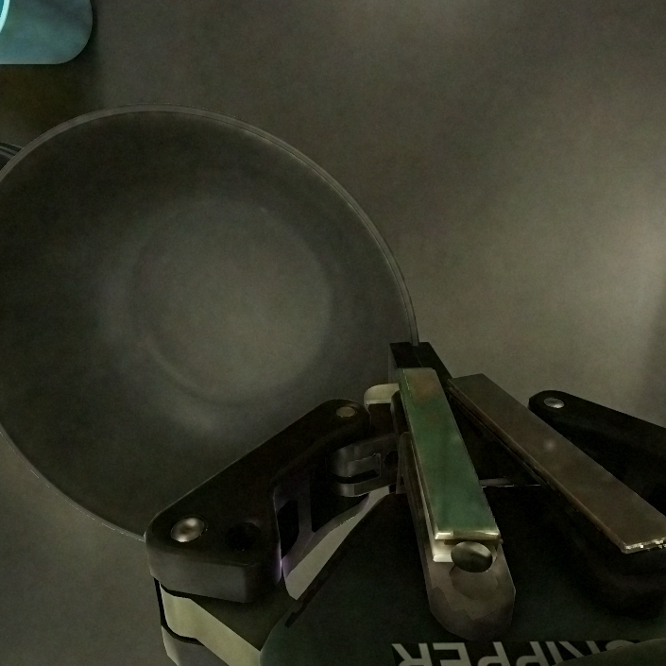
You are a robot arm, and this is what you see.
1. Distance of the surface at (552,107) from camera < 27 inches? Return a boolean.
True
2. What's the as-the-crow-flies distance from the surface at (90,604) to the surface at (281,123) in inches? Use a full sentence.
The surface at (90,604) and the surface at (281,123) are 18 inches apart.
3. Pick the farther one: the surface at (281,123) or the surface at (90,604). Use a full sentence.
Of the two, the surface at (281,123) and the surface at (90,604), the farther is the surface at (90,604).
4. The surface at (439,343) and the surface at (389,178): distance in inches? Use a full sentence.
The actual distance between the surface at (439,343) and the surface at (389,178) is close to 4 inches.
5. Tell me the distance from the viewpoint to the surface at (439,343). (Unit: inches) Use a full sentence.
The range from the camera to the surface at (439,343) is 13 inches.
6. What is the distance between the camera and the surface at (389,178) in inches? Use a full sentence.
Along the camera's viewing axis, the surface at (389,178) is 12 inches out.
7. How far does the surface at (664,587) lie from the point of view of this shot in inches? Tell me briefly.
The depth of the surface at (664,587) is 3 inches.
